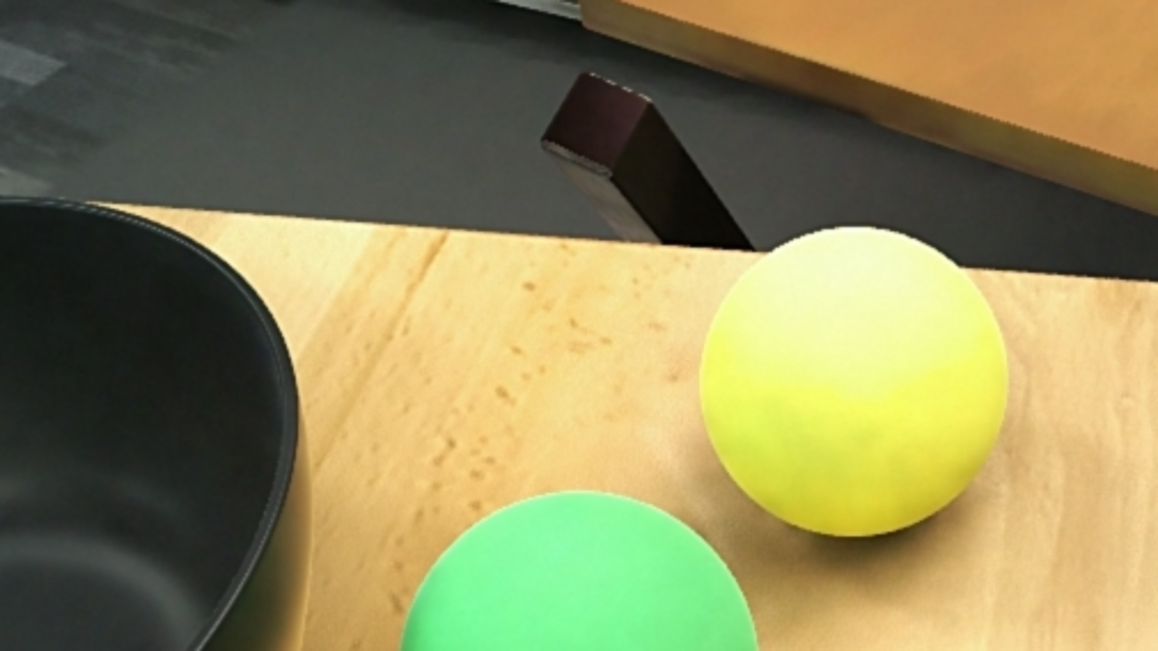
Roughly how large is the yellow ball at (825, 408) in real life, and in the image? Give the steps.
Physical size ≈ 5.7 cm
Opposite edges: (745, 490), (962, 272)
Size in pixels = √((962 − 745)² + (490 − 272)²) = 308 px
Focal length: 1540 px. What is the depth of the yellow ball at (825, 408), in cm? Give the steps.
Depth = focal length × physical size ÷ size in pixels = 1540 × 5.7 ÷ 308 = 28.5 cm
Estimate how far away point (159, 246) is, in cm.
29.1
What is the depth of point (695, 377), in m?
0.347
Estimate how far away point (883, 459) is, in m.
0.274
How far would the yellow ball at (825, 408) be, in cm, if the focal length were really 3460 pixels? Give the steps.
Depth = focal length × physical size ÷ size in pixels = 3460 × 5.7 ÷ 308 = 64.0 cm
